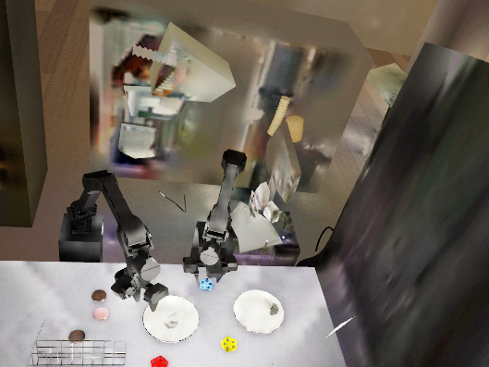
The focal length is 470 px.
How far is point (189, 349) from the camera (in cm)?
146.9
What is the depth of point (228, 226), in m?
1.515
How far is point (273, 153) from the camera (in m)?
2.410
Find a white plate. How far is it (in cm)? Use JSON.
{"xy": [257, 320], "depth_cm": 160.7}
